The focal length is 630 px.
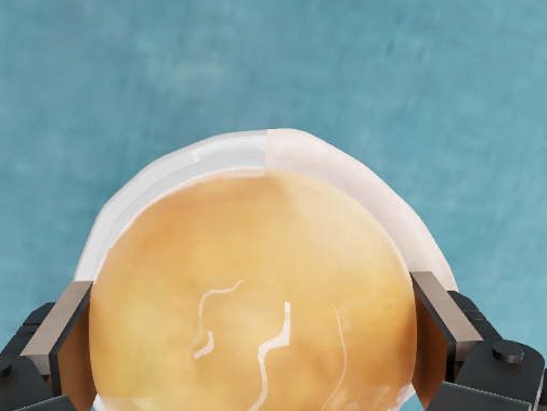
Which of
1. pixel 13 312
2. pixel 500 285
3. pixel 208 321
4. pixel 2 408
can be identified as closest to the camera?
pixel 2 408

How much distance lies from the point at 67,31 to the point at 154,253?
0.509 ft

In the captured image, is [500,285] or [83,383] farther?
[500,285]

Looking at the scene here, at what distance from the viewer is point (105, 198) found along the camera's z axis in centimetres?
26.0

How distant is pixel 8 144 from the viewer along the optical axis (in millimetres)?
250

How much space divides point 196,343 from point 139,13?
169 millimetres

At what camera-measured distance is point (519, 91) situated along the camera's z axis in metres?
0.279

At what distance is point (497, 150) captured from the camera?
0.282 meters

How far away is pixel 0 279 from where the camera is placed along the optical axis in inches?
10.22

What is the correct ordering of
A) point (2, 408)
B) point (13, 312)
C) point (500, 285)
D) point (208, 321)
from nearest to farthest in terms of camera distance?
point (2, 408)
point (208, 321)
point (13, 312)
point (500, 285)

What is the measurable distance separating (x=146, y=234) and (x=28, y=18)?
15.5 centimetres

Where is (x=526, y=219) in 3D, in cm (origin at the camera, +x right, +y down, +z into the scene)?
(11.7, 0.6, 29.1)

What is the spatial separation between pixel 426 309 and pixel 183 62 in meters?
0.163

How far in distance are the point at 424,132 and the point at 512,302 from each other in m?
0.093

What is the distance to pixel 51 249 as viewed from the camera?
261 millimetres

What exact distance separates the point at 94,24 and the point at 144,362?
6.58 inches

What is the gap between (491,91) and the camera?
277mm

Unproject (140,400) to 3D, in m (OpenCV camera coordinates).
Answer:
(-0.026, 0.038, 0.124)

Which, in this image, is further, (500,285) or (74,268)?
(500,285)

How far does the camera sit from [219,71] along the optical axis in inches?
10.14

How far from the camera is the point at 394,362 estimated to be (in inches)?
5.04

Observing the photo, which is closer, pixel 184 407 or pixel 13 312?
pixel 184 407

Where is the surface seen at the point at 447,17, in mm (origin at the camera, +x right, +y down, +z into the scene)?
(74, -79, 268)
